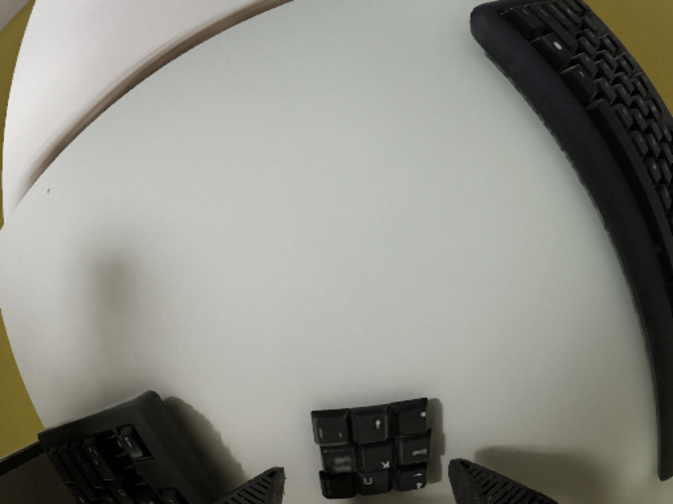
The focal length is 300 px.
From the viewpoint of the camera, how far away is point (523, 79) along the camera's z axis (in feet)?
0.39

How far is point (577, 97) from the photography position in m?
0.11

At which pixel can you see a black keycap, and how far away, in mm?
(337, 460), 109 mm

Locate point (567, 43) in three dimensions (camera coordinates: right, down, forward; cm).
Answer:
(13.3, -12.0, 10.4)

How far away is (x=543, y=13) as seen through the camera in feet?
0.35

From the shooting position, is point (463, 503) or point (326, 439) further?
point (326, 439)

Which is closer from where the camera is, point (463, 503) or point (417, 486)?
point (463, 503)

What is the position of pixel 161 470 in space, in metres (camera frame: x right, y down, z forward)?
(-0.083, 0.103, 0.096)

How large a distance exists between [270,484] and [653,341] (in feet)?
0.76

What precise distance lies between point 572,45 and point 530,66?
4.2cm

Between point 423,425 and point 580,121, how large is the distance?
0.17 meters

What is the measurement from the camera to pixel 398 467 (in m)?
0.11

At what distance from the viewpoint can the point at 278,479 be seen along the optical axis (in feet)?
0.29

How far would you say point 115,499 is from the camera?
9.2cm

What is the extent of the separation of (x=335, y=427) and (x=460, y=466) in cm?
5.5

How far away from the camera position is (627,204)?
0.10 metres

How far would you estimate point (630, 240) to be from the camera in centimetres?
10.8
